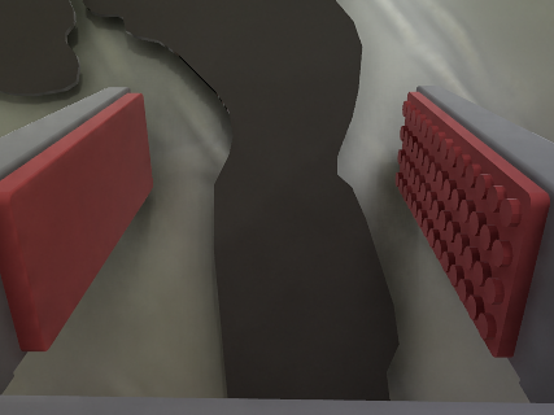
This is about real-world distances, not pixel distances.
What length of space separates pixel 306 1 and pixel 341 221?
56 millimetres

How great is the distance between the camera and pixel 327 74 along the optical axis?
0.386 feet

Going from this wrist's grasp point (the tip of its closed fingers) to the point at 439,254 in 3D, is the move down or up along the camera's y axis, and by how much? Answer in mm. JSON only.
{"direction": "down", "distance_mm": 22}

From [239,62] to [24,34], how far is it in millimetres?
54

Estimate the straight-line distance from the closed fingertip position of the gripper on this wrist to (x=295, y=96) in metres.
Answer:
0.014

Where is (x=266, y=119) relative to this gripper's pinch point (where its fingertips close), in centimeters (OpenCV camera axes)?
(-0.1, -0.5, 0.5)

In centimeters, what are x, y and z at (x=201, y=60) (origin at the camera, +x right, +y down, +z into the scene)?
(-1.8, -3.5, 11.8)

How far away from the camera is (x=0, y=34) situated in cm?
12.1

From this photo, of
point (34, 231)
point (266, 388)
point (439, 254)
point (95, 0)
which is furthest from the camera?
point (95, 0)

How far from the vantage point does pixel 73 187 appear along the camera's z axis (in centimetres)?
6.9

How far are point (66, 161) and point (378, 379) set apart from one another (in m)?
0.074

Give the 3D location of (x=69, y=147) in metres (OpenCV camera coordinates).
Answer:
(-0.029, -0.008, 0.068)

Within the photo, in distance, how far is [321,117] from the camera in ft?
0.376

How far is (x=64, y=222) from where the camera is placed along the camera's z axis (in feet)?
0.216

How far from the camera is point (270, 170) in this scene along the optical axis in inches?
4.38

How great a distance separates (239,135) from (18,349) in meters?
0.067

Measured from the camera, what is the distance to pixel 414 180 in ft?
0.307

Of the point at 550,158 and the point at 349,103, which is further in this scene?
the point at 349,103

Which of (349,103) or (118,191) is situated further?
(349,103)

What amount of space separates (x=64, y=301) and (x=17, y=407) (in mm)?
44

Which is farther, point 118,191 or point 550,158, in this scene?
point 118,191

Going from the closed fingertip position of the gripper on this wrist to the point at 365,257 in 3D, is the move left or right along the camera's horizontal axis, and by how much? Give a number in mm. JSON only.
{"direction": "right", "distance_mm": 20}

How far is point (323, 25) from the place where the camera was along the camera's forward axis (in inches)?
4.77

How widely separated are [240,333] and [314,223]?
0.028m

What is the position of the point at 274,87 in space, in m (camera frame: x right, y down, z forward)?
(-0.001, -0.028, 0.116)

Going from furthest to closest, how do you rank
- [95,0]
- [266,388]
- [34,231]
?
[95,0]
[266,388]
[34,231]

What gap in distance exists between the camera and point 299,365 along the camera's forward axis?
0.103 metres
